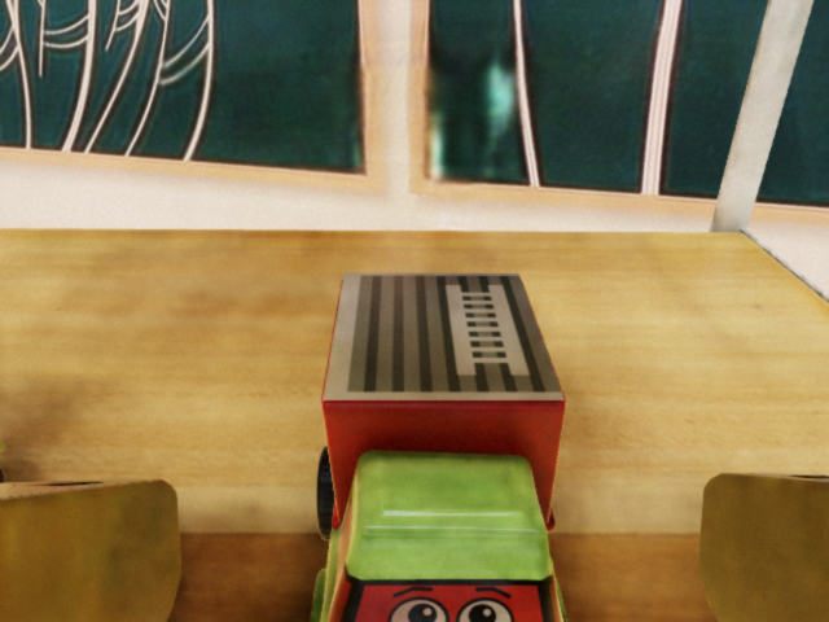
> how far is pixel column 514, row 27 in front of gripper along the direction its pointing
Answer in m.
approx. 0.292 m
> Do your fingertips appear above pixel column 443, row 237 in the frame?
no
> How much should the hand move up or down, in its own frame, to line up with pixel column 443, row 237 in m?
up 0.033 m
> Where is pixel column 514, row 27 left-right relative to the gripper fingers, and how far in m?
right 0.055 m
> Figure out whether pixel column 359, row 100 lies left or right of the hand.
left
